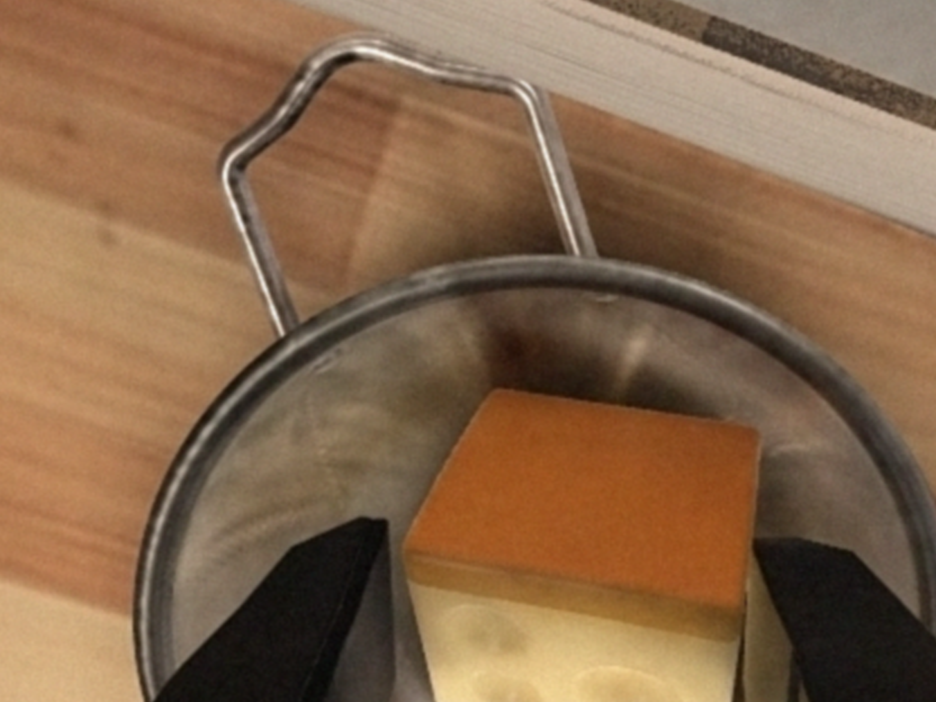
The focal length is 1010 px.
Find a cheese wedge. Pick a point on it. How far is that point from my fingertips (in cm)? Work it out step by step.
Where the fingertips would meet: pixel (576, 613), depth ≈ 12.4 cm
Cheese wedge: pixel (523, 556), depth ≈ 10.7 cm
Forward = object depth - fingertip depth = 10.7 - 12.4 = -1.7 cm
Right of the fingertips ≈ -0.5 cm
Down from the fingertips ≈ -1.2 cm
Straight-line distance = sqrt(forward^2 + right^2 + down^2) = sqrt((-1.7)^2 + (-0.5)^2 + (-1.2)^2) = 2.1 cm
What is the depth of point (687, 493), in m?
0.117
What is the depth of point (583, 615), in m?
0.109
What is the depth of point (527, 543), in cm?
10.9
